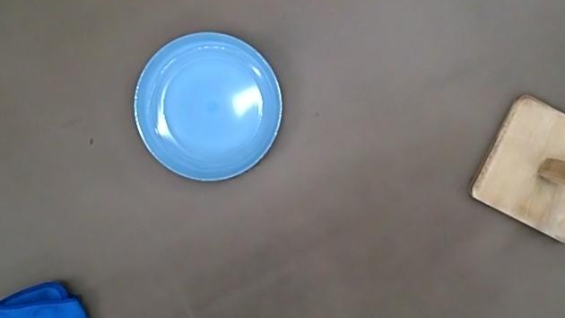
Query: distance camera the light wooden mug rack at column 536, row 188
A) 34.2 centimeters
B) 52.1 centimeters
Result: B)
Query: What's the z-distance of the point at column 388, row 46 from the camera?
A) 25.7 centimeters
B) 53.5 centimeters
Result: B)
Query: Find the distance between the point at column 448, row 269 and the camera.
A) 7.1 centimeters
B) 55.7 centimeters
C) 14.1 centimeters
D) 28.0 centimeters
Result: B)
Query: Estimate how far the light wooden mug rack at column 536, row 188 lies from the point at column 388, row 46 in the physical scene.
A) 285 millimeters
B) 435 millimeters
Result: A)
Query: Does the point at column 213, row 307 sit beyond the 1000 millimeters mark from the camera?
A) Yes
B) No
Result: B)
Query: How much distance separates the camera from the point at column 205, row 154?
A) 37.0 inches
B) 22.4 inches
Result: B)
